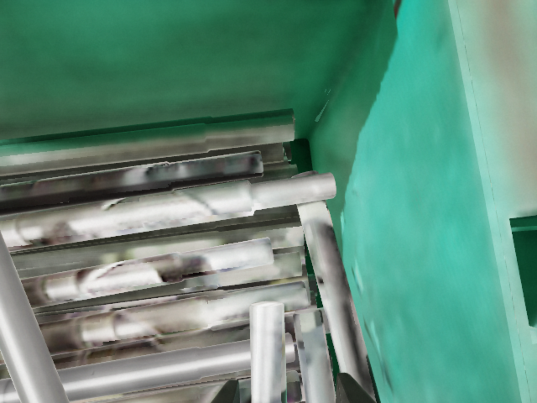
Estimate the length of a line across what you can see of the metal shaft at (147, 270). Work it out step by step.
Actual span: about 1.1 cm
Edges: (145, 257), (150, 287)
Apparent span = sqrt((150 - 145)^2 + (287 - 257)^2) = 30 px
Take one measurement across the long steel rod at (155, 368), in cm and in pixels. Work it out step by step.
Actual span: about 1.1 cm
Edges: (153, 353), (158, 386)
Apparent span = sqrt((158 - 153)^2 + (386 - 353)^2) = 33 px
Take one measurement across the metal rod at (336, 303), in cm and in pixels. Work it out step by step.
Actual span: about 1.1 cm
Edges: (323, 307), (353, 299)
Apparent span = sqrt((353 - 323)^2 + (307 - 299)^2) = 31 px
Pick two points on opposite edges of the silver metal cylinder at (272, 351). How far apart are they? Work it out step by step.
Actual span: about 1.0 cm
Edges: (250, 352), (285, 351)
Apparent span = sqrt((285 - 250)^2 + (352 - 351)^2) = 35 px
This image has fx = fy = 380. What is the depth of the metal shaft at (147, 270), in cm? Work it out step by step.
Distance from the camera = focal length * actual span / apparent span = 380 * 1.1 / 30 = 13.9 cm
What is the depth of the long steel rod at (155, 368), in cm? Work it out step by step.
Distance from the camera = focal length * actual span / apparent span = 380 * 1.1 / 33 = 12.7 cm
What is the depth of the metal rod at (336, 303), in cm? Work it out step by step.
Distance from the camera = focal length * actual span / apparent span = 380 * 1.1 / 31 = 13.5 cm
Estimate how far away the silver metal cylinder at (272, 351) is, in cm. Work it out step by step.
Distance from the camera = focal length * actual span / apparent span = 380 * 1.0 / 35 = 10.9 cm
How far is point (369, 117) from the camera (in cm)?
11.8
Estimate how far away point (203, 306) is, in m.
0.13
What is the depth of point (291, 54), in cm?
12.3
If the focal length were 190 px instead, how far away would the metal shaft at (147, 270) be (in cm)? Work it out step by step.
Distance from the camera = focal length * actual span / apparent span = 190 * 1.1 / 30 = 7.0 cm
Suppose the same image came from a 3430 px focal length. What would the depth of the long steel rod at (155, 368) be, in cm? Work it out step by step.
Distance from the camera = focal length * actual span / apparent span = 3430 * 1.1 / 33 = 114.3 cm
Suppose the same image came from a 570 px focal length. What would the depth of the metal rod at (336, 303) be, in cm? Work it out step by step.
Distance from the camera = focal length * actual span / apparent span = 570 * 1.1 / 31 = 20.2 cm
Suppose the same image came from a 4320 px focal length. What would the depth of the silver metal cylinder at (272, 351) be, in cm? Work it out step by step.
Distance from the camera = focal length * actual span / apparent span = 4320 * 1.0 / 35 = 123.4 cm
